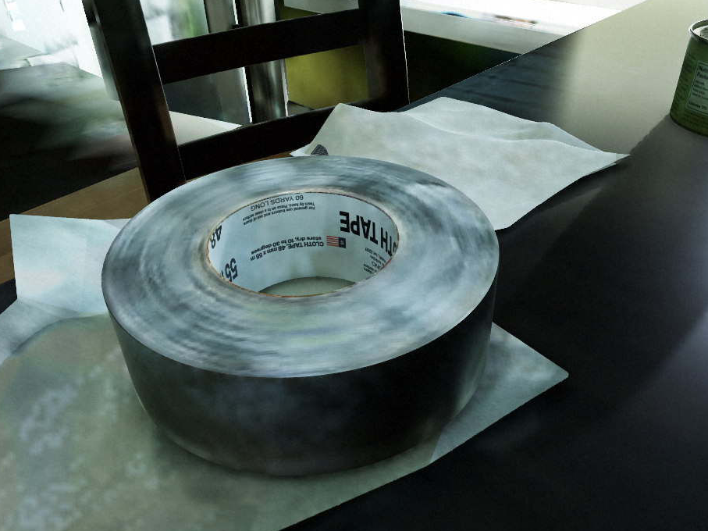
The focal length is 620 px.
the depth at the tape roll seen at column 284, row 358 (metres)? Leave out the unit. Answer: 0.192
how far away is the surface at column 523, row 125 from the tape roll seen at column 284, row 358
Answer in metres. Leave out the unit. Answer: 0.310
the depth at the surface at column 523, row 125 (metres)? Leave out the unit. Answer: 0.436
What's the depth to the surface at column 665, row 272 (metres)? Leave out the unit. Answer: 0.304
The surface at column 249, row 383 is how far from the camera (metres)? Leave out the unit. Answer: 0.187
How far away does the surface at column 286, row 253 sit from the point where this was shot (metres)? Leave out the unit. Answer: 0.296
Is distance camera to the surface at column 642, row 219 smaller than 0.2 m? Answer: no
